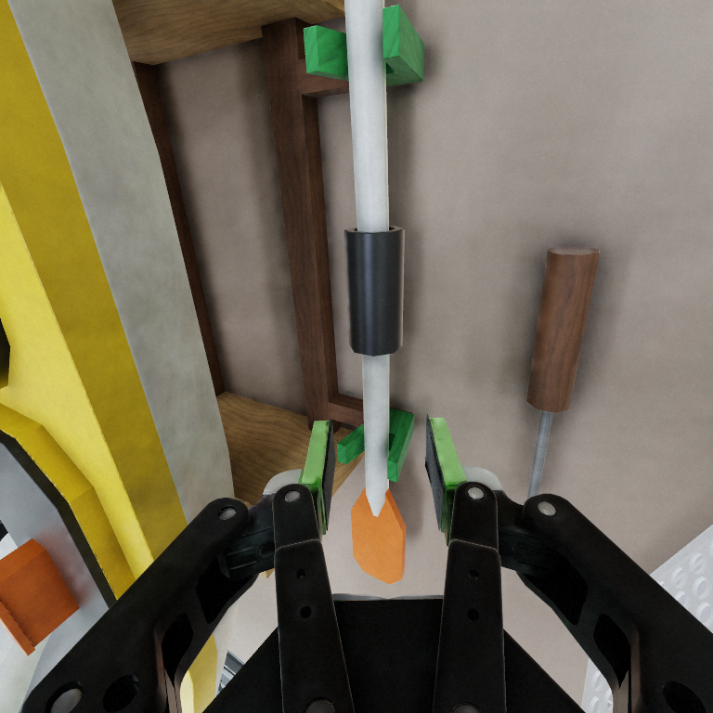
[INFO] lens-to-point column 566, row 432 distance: 18 cm
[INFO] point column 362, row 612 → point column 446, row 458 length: 6 cm
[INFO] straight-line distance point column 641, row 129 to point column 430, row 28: 8 cm
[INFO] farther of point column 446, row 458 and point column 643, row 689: point column 446, row 458
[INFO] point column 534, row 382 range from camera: 17 cm
